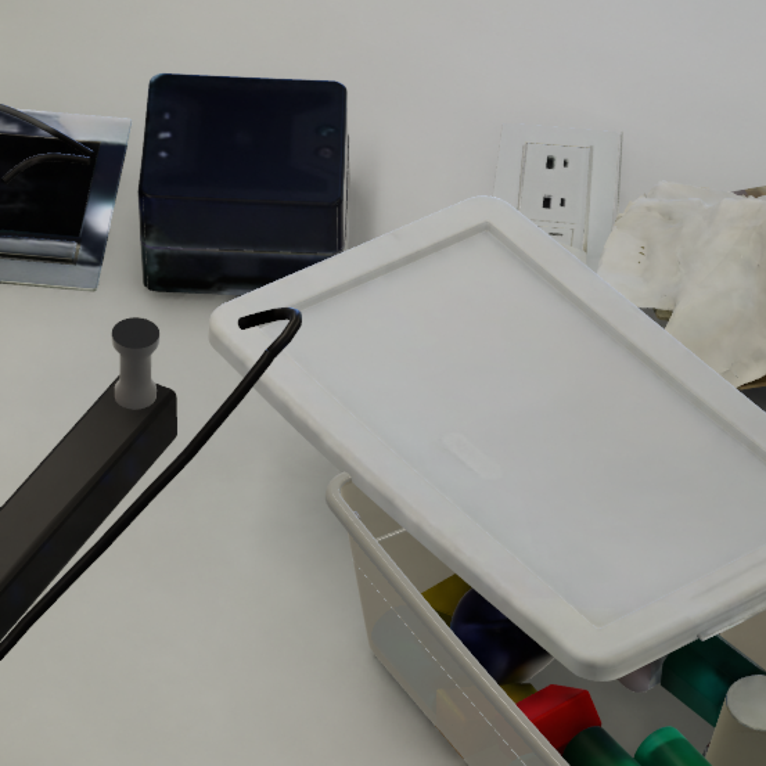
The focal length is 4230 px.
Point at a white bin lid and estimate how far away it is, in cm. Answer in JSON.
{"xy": [514, 340], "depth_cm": 226.8}
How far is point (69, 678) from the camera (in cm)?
221.8
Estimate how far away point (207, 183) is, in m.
2.426
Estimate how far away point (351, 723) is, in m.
2.206
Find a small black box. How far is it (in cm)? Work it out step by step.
Position in the image: (270, 169)
Opposite edges: (138, 181), (350, 191)
Size in the image = sqrt((350 - 138)**2 + (191 - 181)**2) = 212 px
Real size ~ 12.2 cm
Depth = focal length * real size / size in the image = 4230 * 12.2 / 212 = 243.4 cm
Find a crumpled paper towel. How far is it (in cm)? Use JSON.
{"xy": [709, 276], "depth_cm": 239.7}
